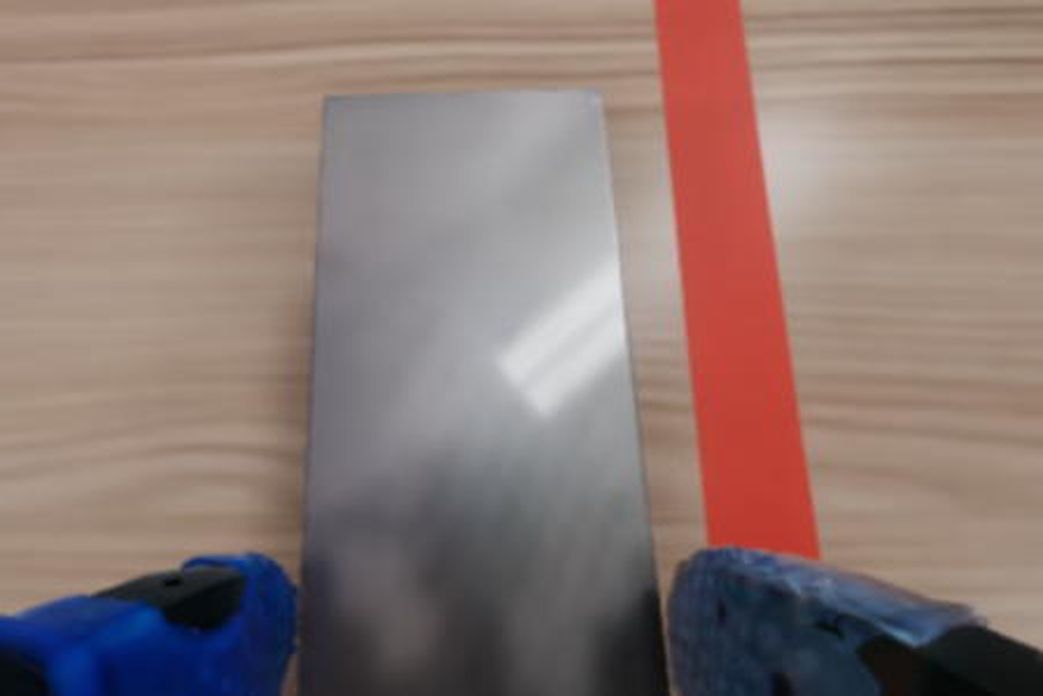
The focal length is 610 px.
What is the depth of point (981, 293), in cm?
12.4
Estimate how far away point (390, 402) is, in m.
0.081
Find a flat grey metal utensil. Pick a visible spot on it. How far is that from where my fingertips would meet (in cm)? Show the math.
Where the fingertips would meet: pixel (479, 569), depth ~ 7.6 cm
Flat grey metal utensil: pixel (472, 601), depth ~ 7.3 cm
Forward = object depth - fingertip depth = 7.3 - 7.6 = -0.3 cm
Right of the fingertips ~ -0.1 cm
Down from the fingertips ~ 0.3 cm
Straight-line distance = sqrt(forward**2 + right**2 + down**2) = sqrt((-0.3)**2 + (-0.1)**2 + 0.3**2) = 0.4 cm
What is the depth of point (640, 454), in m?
0.079
